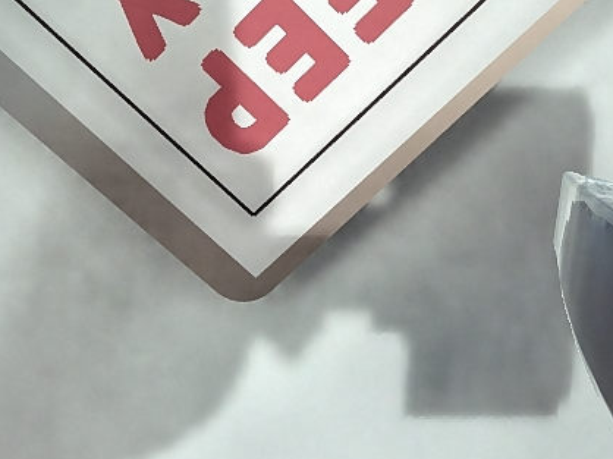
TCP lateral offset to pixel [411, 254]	2.7 centimeters right
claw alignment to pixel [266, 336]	0.2 centimeters right, 3.7 centimeters down
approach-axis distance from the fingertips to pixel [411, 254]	2.3 centimeters
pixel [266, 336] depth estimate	16.4 centimeters
